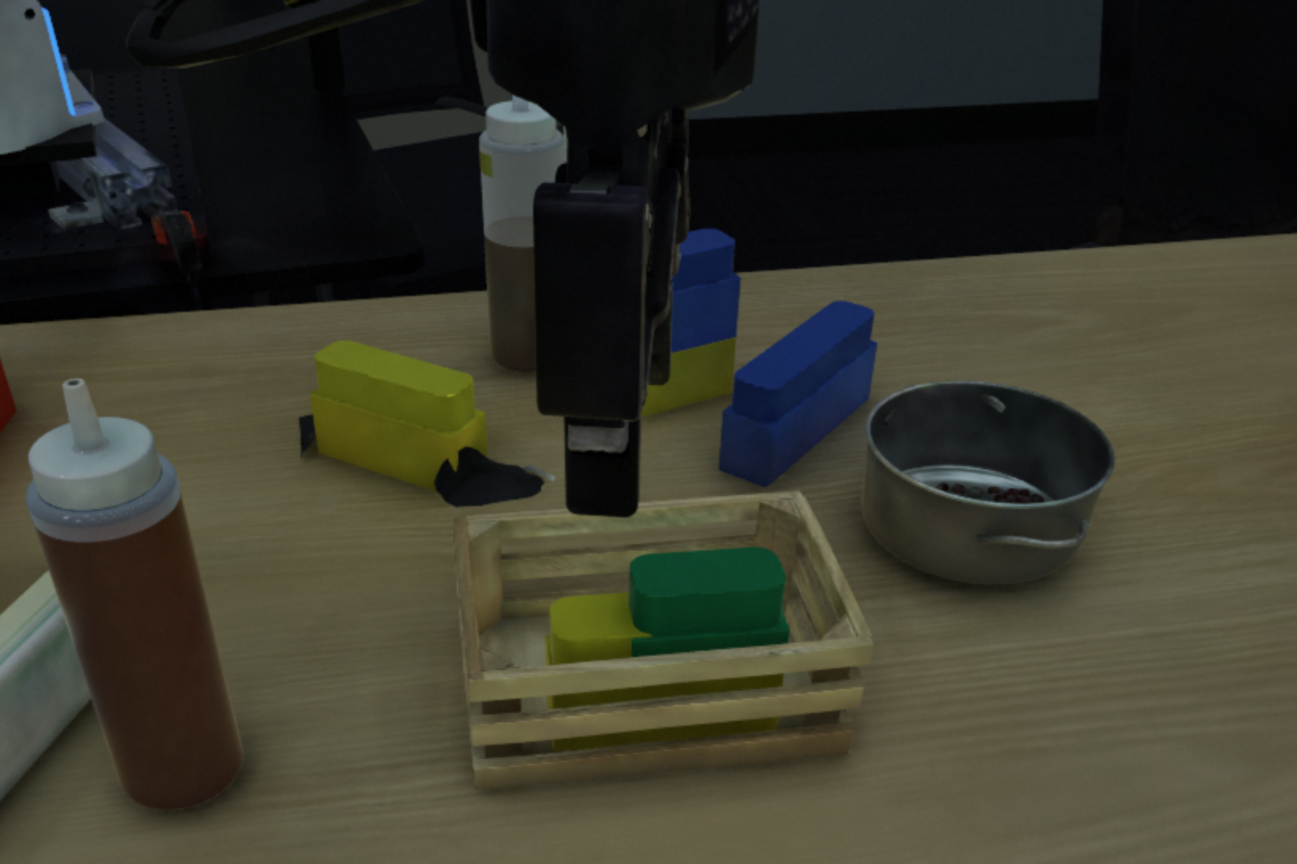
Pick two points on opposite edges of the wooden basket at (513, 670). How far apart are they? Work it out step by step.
Real span ~ 15.9 cm
Edges: (461, 653), (863, 617)
Apparent span = sqrt((863 - 461)**2 + (653 - 617)**2) = 404 px
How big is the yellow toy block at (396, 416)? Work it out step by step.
Real span ~ 10.0 cm
Edges: (312, 393), (486, 442)
Apparent span = sqrt((486 - 312)**2 + (442 - 393)**2) = 181 px
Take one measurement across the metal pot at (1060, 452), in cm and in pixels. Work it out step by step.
Real span ~ 11.1 cm
Edges: (864, 474), (1101, 490)
Apparent span = sqrt((1101 - 864)**2 + (490 - 474)**2) = 238 px
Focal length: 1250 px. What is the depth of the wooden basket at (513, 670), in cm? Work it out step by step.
Distance = focal length * real span / apparent span = 1250 * 15.9 / 404 = 49.2 cm
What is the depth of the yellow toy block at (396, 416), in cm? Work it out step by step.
Distance = focal length * real span / apparent span = 1250 * 10.0 / 181 = 69.1 cm
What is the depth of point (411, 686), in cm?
55.1
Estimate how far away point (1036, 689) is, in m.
0.56
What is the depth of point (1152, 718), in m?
0.54
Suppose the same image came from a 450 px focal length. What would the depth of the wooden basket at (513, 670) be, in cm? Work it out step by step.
Distance = focal length * real span / apparent span = 450 * 15.9 / 404 = 17.7 cm
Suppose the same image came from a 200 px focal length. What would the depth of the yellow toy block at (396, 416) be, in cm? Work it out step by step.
Distance = focal length * real span / apparent span = 200 * 10.0 / 181 = 11.0 cm
